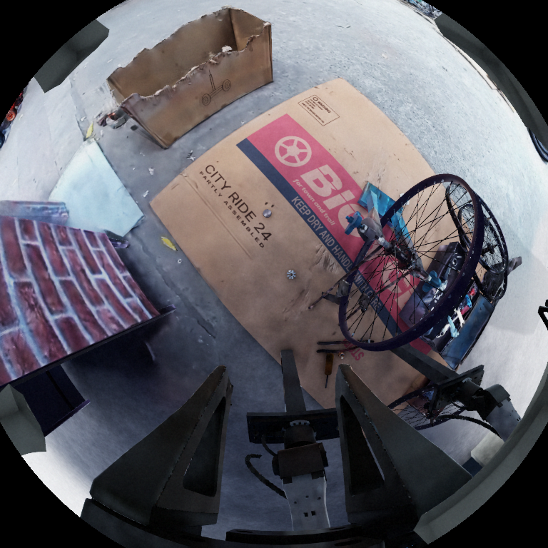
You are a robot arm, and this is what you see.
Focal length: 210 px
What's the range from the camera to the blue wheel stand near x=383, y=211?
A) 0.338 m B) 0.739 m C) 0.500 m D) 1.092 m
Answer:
B
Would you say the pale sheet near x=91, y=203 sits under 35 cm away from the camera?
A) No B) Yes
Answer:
A
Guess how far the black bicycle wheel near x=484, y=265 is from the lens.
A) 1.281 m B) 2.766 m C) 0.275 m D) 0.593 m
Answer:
D
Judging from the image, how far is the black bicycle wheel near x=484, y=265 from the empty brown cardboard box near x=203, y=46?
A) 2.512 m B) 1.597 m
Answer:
B
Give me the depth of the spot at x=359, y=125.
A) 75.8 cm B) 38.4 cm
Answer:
A
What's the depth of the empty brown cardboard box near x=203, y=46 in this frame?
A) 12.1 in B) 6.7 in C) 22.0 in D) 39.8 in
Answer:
C
